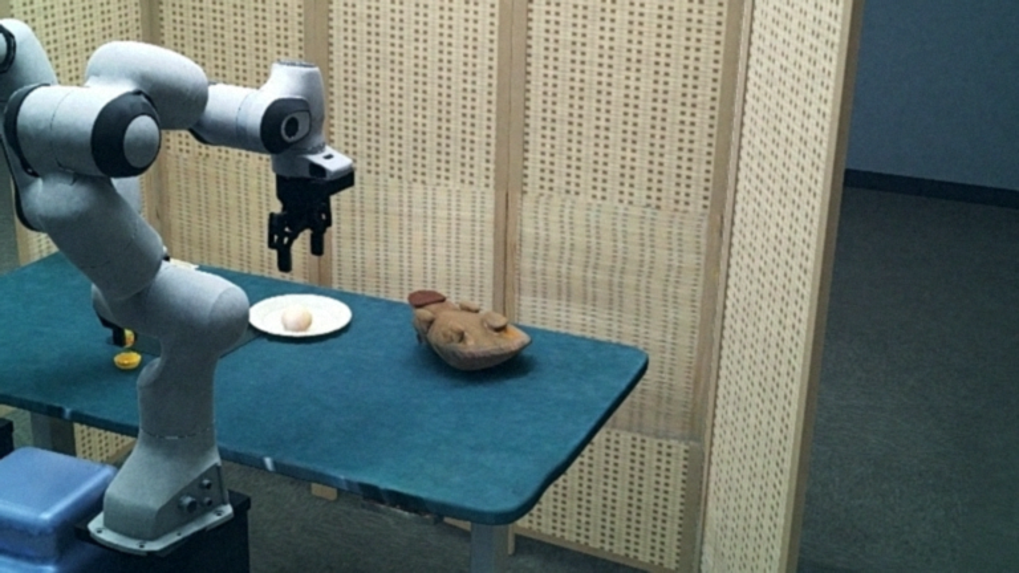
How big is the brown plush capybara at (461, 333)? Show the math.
Actual span ~ 20.2 cm
Edges: (414, 314), (513, 355)
Span in pixels = sqrt((513 - 414)**2 + (355 - 314)**2) = 107 px
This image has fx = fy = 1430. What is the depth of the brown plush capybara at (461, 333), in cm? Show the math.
Depth = focal length * actual span / span in pixels = 1430 * 20.2 / 107 = 270.0 cm
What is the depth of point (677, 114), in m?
2.913
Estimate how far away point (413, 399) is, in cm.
259.0
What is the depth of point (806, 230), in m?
2.009
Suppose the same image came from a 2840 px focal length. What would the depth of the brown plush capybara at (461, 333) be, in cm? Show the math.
Depth = focal length * actual span / span in pixels = 2840 * 20.2 / 107 = 536.1 cm
